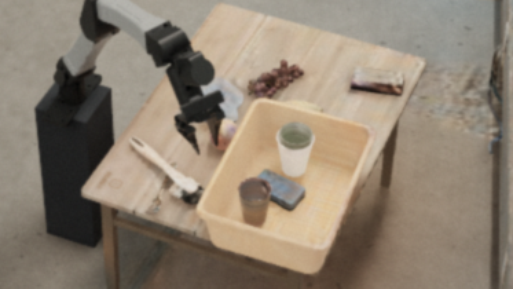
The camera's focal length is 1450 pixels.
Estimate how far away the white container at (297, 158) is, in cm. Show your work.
True size ≈ 7.0 cm
Edge pixels: (279, 152), (309, 157)
Size in the image = √((309 − 279)² + (157 − 152)²) = 30 px
Depth = focal length × true size / size in the image = 1450 × 7.0 / 30 = 338.3 cm
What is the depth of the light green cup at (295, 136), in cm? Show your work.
True size ≈ 7.6 cm
Edge pixels: (279, 136), (312, 136)
Size in the image = 312 − 279 = 33 px
Depth = focal length × true size / size in the image = 1450 × 7.6 / 33 = 333.9 cm
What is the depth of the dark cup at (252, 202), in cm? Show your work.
True size ≈ 6.2 cm
Edge pixels: (241, 202), (269, 202)
Size in the image = 269 − 241 = 28 px
Depth = focal length × true size / size in the image = 1450 × 6.2 / 28 = 321.1 cm
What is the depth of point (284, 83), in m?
3.608
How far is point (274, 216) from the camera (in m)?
3.268
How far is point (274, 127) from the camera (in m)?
3.417
